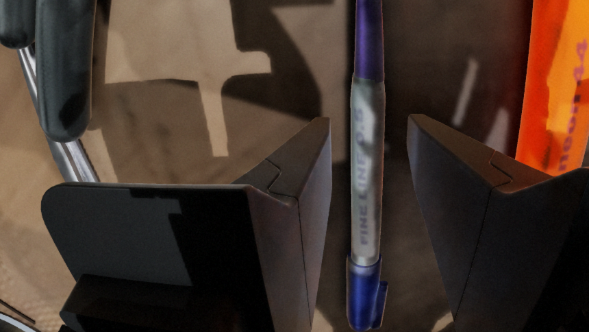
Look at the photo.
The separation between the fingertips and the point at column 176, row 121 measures 61 millimetres.
